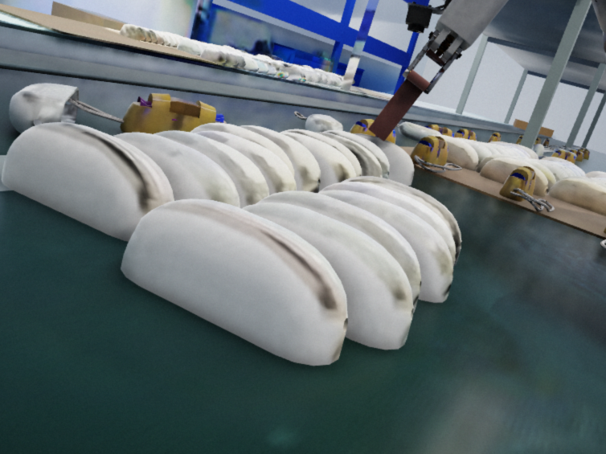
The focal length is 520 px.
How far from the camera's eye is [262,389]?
164 mm

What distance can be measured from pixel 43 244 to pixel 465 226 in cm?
34.1

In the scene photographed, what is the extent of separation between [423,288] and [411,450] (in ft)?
0.386

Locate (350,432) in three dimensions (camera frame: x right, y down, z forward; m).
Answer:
(0.014, 0.061, 0.156)

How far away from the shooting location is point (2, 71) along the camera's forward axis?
0.567 meters

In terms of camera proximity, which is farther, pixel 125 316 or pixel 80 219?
pixel 80 219

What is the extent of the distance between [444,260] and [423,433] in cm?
11.5

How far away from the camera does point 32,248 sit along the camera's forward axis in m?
0.209

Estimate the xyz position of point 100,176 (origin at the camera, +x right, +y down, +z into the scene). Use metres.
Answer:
(-0.091, -0.023, 0.235)

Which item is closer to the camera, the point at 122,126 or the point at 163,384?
the point at 163,384

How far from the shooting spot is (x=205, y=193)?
25.6 cm

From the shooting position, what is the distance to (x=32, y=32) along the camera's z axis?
1.007 meters

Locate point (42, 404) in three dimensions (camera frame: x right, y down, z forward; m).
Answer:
(-0.066, 0.045, 0.135)

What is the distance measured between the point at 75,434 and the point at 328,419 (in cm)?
7.0

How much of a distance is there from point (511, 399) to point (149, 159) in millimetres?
188

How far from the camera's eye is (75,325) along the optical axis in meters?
0.169

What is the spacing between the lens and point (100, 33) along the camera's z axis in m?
1.243

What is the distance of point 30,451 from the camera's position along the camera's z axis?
122 mm

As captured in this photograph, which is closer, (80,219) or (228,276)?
(228,276)

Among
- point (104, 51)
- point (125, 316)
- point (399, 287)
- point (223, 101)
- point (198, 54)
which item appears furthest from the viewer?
point (198, 54)

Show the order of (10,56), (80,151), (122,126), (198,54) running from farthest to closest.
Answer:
(198,54) → (10,56) → (122,126) → (80,151)

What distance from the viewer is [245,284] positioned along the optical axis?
18.4cm

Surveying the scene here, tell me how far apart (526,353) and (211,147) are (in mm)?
197
